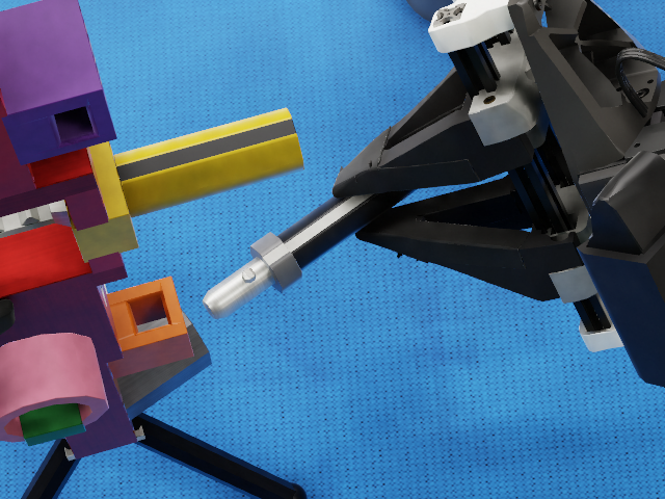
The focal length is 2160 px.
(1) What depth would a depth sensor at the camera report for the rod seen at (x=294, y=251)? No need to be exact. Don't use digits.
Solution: eighty centimetres
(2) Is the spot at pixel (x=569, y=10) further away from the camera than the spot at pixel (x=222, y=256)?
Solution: no
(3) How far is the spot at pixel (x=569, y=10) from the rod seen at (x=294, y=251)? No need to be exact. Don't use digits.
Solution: fourteen centimetres
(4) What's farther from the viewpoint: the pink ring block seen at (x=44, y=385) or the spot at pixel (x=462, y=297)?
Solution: the spot at pixel (x=462, y=297)
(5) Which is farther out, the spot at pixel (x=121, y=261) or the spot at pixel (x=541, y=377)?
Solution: the spot at pixel (x=541, y=377)
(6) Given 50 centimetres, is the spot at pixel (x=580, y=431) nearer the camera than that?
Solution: no
